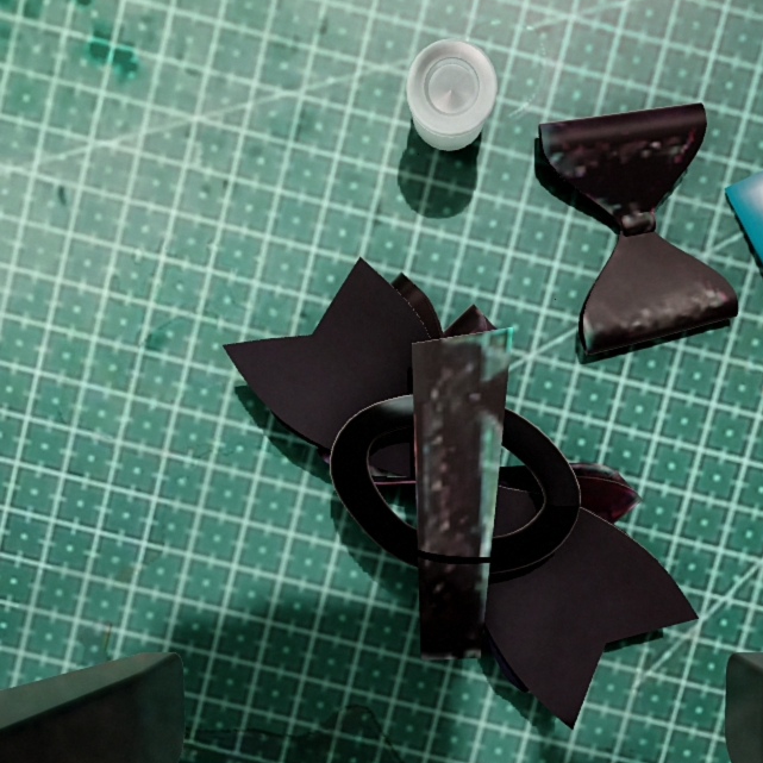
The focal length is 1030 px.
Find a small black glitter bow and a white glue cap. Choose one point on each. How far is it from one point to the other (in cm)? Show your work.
Small black glitter bow: pixel (648, 308), depth ≈ 21.1 cm
White glue cap: pixel (464, 93), depth ≈ 18.8 cm
Difference across the image ≈ 5.3 cm
Depth difference = 21.1 − 18.8 = 2.3 cm
Distance = √(difference across the image² + depth difference²) = √(5.3² + 2.3²) = 5.8 cm
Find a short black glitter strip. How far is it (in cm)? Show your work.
Location: (455, 481)
Edges: (462, 335), (462, 556)
Apparent size = 556 − 335 = 221 px
True size ≈ 4.1 cm
Distance = focal length × true size ÷ apparent size = 1030 × 4.1 ÷ 221 = 19.1 cm
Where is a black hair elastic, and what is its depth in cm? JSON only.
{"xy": [361, 491], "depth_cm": 18.9}
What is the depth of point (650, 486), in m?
0.222
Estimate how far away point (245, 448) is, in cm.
22.1
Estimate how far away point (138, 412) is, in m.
0.220
